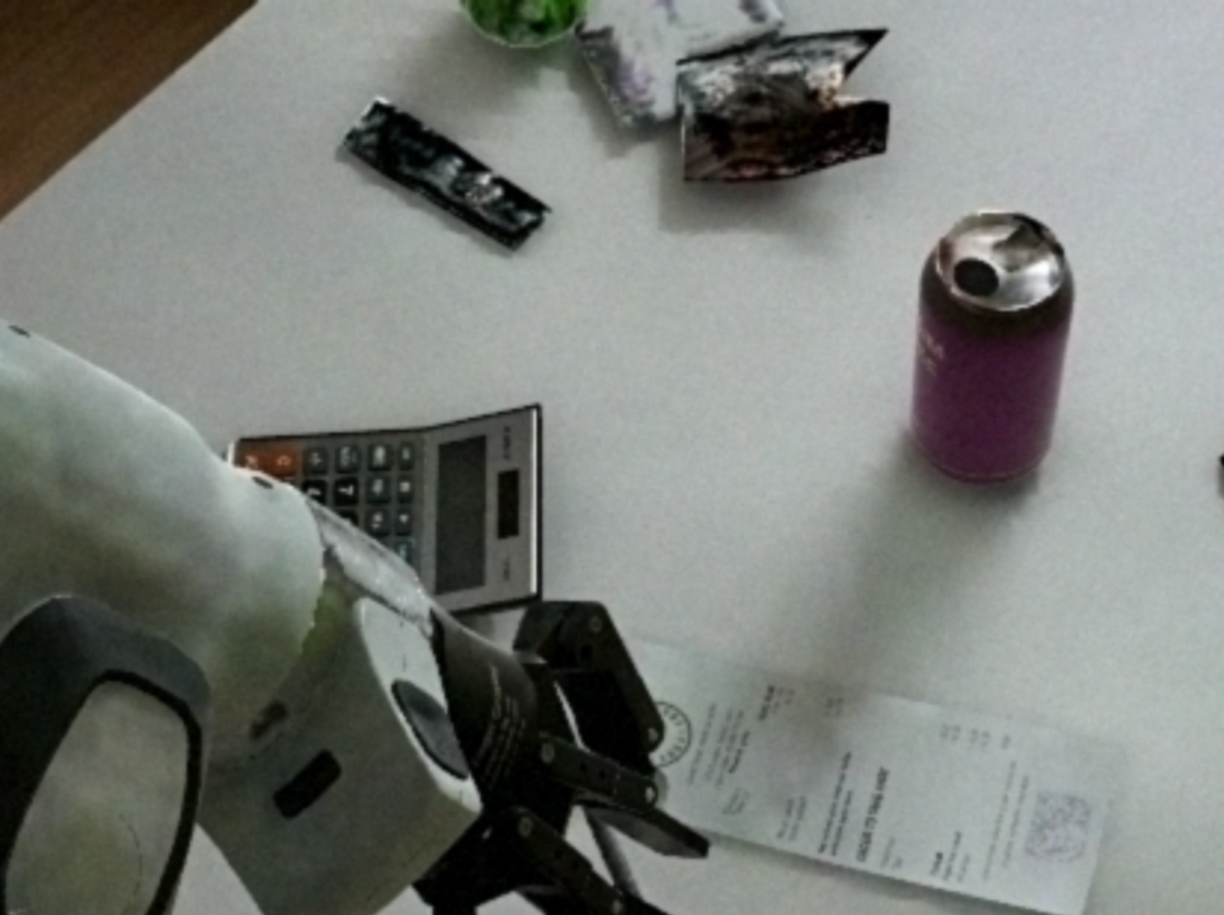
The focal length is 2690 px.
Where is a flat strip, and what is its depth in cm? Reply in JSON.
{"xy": [469, 179], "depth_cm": 129.6}
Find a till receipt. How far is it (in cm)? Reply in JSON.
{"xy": [843, 762], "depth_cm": 112.7}
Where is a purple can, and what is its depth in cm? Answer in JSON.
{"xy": [967, 424], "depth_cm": 116.5}
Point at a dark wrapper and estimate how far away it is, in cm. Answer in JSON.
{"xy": [742, 102], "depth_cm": 130.6}
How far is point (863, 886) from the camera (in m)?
1.098
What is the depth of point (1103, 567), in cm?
118.7
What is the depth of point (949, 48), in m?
1.358
